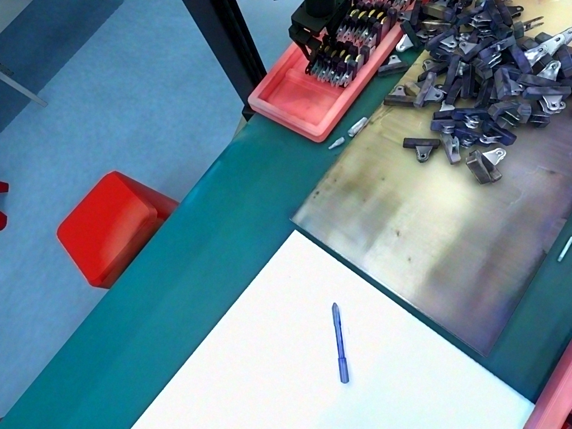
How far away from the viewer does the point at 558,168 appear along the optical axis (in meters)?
0.467

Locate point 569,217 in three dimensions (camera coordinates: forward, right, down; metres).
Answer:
(0.453, 0.448, 0.005)

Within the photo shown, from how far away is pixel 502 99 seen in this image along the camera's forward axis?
50.1 centimetres

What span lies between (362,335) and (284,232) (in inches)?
9.11

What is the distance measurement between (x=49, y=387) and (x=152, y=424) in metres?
0.276

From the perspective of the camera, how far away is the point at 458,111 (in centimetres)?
50.1

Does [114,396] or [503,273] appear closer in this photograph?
[503,273]

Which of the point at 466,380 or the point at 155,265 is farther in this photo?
the point at 155,265

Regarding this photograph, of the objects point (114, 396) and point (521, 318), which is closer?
point (521, 318)

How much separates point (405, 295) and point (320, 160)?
30.6cm

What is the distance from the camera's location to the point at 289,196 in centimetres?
59.5

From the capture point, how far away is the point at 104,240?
0.948m

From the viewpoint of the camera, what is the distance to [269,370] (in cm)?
48.2

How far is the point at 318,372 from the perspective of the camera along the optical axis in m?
0.462

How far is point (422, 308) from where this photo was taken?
1.489 ft

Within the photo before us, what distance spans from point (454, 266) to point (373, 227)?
0.140 m

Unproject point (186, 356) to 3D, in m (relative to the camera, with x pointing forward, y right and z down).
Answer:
(0.543, -0.188, 0.269)
